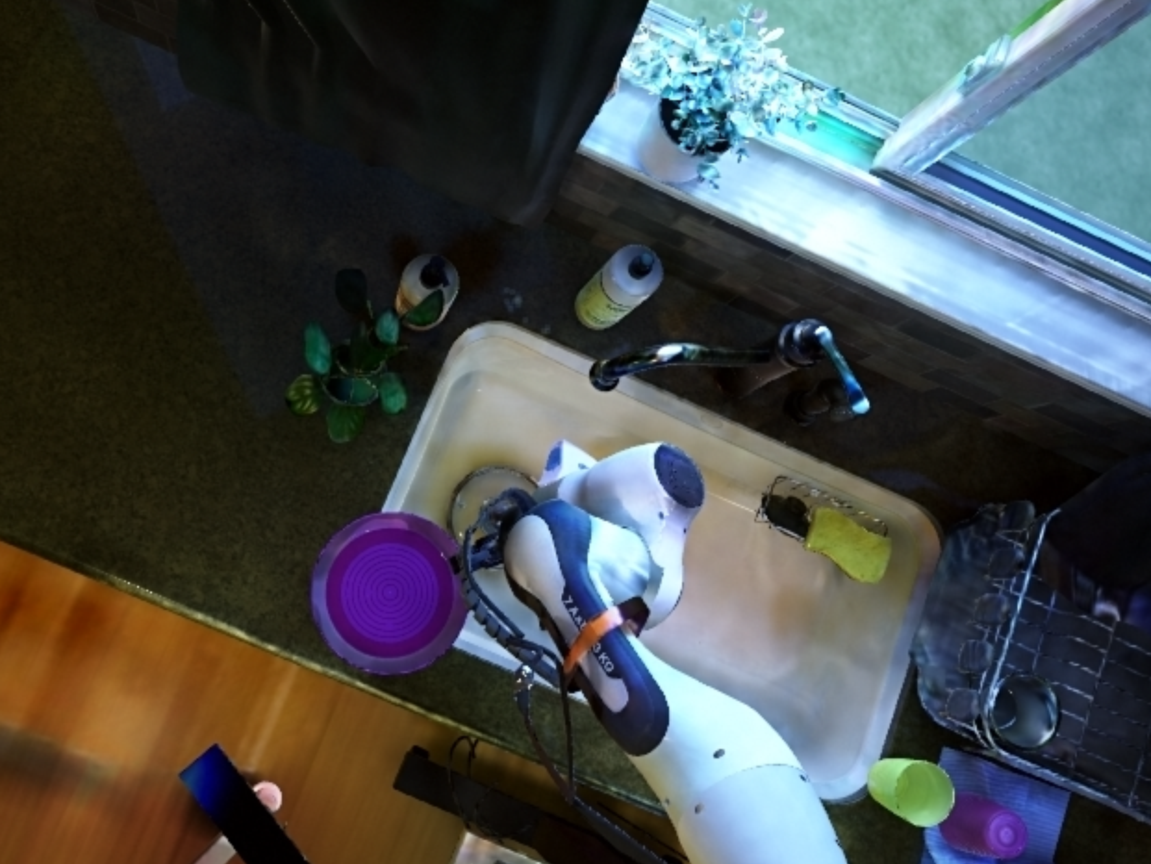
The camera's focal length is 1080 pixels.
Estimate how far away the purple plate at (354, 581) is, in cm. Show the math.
True size: about 18.7 cm
Edge pixels: (375, 513), (399, 674)
Size in pixels = sqrt((399 - 375)^2 + (674 - 513)^2) = 163 px
Distance = focal length * true size / size in pixels = 1080 * 18.7 / 163 = 123.9 cm
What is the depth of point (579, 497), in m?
1.077
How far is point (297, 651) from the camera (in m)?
1.300
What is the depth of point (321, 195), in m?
1.384
